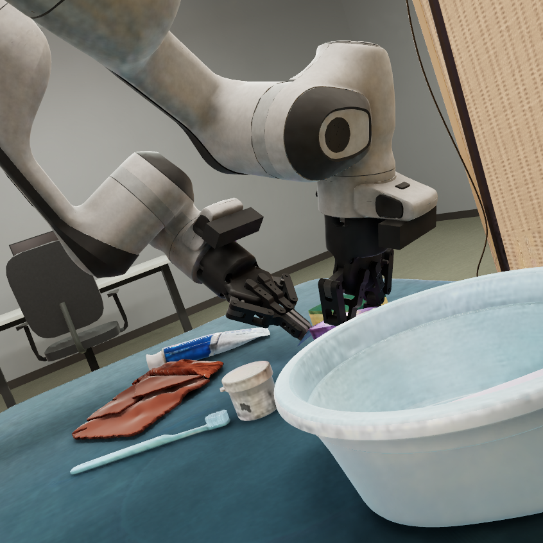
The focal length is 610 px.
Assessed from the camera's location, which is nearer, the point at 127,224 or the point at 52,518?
the point at 52,518

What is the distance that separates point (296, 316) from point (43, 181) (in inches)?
13.96

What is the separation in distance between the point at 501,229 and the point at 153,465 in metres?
1.390

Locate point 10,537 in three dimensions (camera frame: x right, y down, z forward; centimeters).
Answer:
(-24.0, 24.5, 56.4)

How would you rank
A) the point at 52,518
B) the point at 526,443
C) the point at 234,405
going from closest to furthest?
the point at 526,443 → the point at 52,518 → the point at 234,405

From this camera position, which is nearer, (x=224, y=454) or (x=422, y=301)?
(x=422, y=301)

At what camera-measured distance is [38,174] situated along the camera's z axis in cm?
73.1

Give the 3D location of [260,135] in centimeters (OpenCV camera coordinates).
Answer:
(-1.0, -12.8, 57.5)

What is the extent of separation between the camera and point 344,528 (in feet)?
1.295

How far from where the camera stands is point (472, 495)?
332 mm

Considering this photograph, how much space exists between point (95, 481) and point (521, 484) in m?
0.448

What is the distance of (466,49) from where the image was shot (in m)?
1.584

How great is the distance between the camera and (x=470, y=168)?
1744 millimetres

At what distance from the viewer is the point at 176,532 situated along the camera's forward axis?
1.532 feet

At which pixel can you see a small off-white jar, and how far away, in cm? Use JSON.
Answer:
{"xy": [252, 402], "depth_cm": 63.0}

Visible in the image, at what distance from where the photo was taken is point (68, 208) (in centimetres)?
75.6

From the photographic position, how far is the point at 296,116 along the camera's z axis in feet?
1.802

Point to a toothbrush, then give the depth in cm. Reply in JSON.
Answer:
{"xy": [218, 418], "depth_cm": 64.5}

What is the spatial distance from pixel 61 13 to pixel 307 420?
30.5cm

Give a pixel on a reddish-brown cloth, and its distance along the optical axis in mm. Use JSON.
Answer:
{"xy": [142, 394], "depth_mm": 807}
